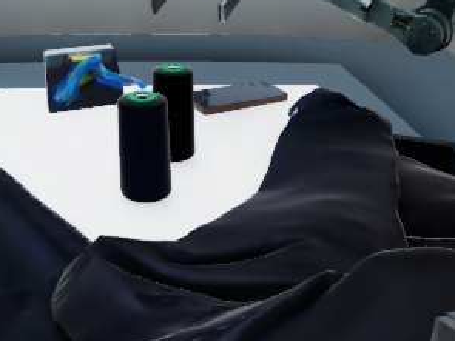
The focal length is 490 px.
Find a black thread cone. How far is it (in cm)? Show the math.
Pixel: (134, 162)
Endpoints: (142, 91), (146, 203)
Size in the image = √((146 - 142)² + (203 - 91)²) = 112 px
Physical size ≈ 11.4 cm
Depth = focal length · physical size / size in the image = 490 · 11.4 / 112 = 49.9 cm
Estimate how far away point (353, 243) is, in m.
0.334
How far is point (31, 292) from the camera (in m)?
0.351
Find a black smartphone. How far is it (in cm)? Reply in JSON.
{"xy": [232, 94], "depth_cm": 77.7}
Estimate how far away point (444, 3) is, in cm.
66.3
